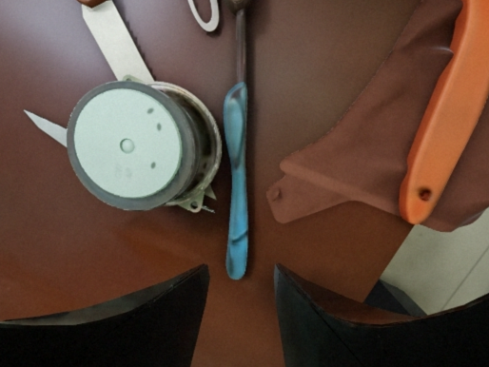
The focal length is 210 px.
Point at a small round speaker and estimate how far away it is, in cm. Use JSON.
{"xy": [170, 132], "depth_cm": 9.9}
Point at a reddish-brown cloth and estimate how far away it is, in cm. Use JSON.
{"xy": [361, 167], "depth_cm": 13.6}
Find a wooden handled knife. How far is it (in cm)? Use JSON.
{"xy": [123, 55], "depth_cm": 12.7}
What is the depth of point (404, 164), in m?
0.131
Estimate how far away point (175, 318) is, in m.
0.067
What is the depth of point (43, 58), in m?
0.132
